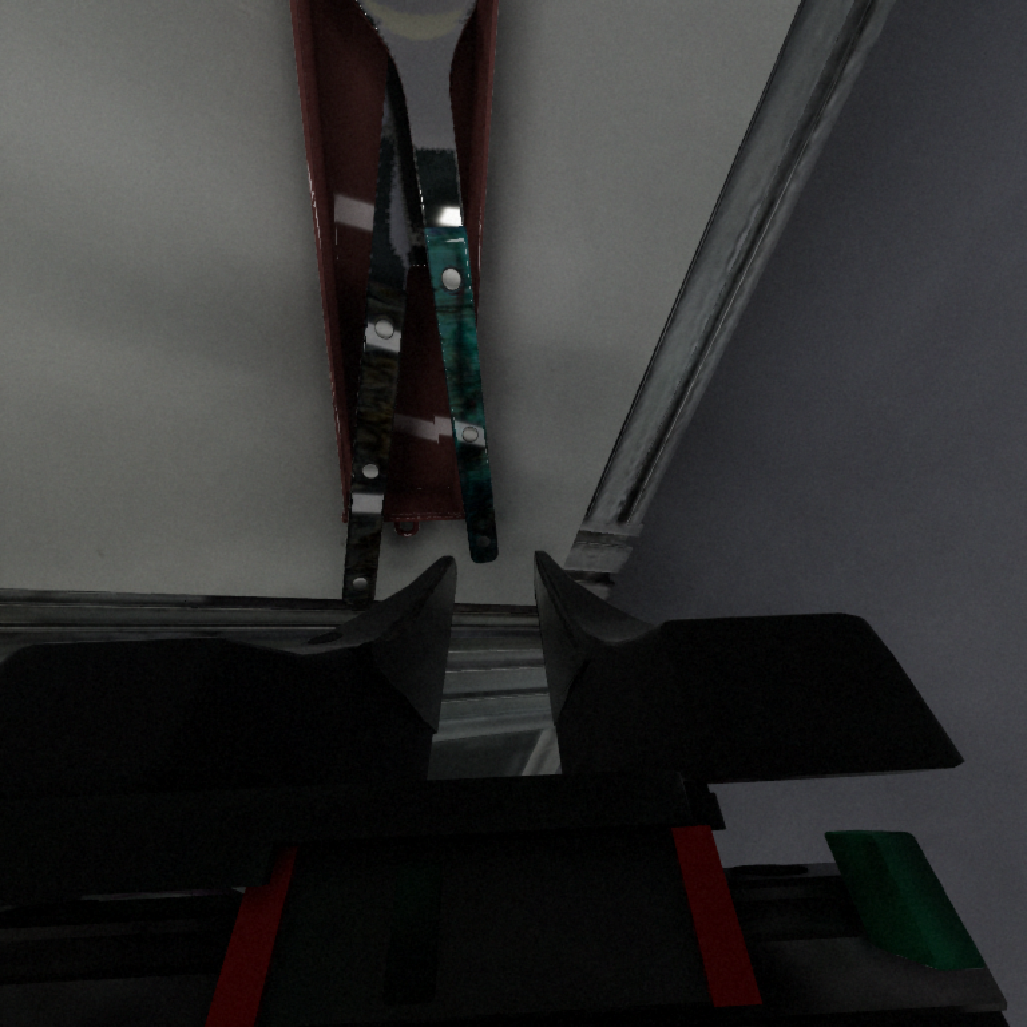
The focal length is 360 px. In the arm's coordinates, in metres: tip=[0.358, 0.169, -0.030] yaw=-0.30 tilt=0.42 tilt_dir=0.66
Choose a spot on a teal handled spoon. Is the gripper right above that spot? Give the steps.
Teal handled spoon: at (416, 54)
Going straight down, the gripper lands at: (487, 535)
Gap right in the picture ≈ -0.007 m
Gap up in the picture ≈ 0.136 m
Picture right, in the arm's axes = (cos(yaw), sin(yaw)) = (cos(-0.30), sin(-0.30)) = (0.955, -0.296)
Picture up, in the arm's axes = (-sin(yaw), cos(yaw)) = (0.296, 0.955)
Move = gap right · picture right + gap up · picture up = -0.007 · (0.955, -0.296) + 0.136 · (0.296, 0.955) = (0.034, 0.132) m
Goal = tip + move = (0.358, 0.169) + (0.034, 0.132) = (0.392, 0.301) m
Length of the move = √(0.034² + 0.132²) = 0.136 m
Lined up (within 0.02 m)? 0.136 ≥ 0.02, so no
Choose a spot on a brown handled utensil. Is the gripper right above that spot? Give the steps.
Brown handled utensil: at (392, 186)
Going straight down, the gripper lands at: (487, 535)
Gap right in the picture ≈ -0.017 m
Gap up in the picture ≈ 0.113 m
Picture right, in the arm's axes = (cos(yaw), sin(yaw)) = (cos(-0.30), sin(-0.30)) = (0.955, -0.296)
Picture up, in the arm's axes = (-sin(yaw), cos(yaw)) = (0.296, 0.955)
Move = gap right · picture right + gap up · picture up = -0.017 · (0.955, -0.296) + 0.113 · (0.296, 0.955) = (0.017, 0.113) m
Goal = tip + move = (0.358, 0.169) + (0.017, 0.113) = (0.375, 0.282) m
Length of the move = √(0.017² + 0.113²) = 0.114 m
Lined up (within 0.02 m)? 0.114 ≥ 0.02, so no
